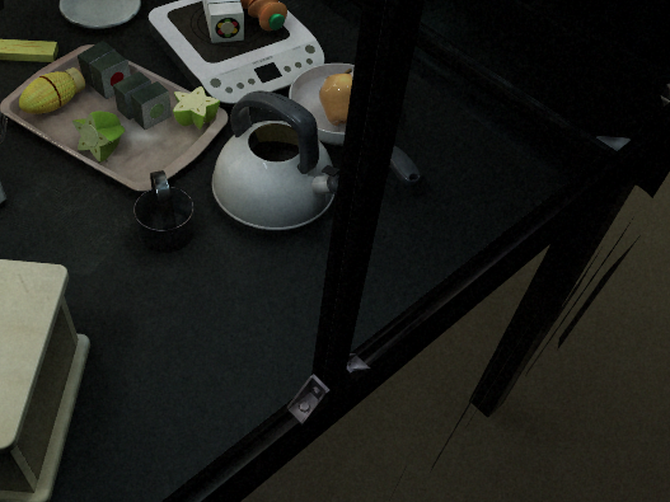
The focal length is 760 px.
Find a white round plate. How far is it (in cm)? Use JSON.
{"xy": [102, 12], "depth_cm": 94.8}
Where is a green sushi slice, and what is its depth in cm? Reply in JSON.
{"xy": [103, 79], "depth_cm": 83.0}
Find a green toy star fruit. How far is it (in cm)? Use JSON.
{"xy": [98, 125], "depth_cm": 77.4}
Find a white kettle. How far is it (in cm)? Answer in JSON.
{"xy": [287, 158], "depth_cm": 81.3}
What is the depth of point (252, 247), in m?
0.742
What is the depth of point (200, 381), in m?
0.650
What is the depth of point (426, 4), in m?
1.004
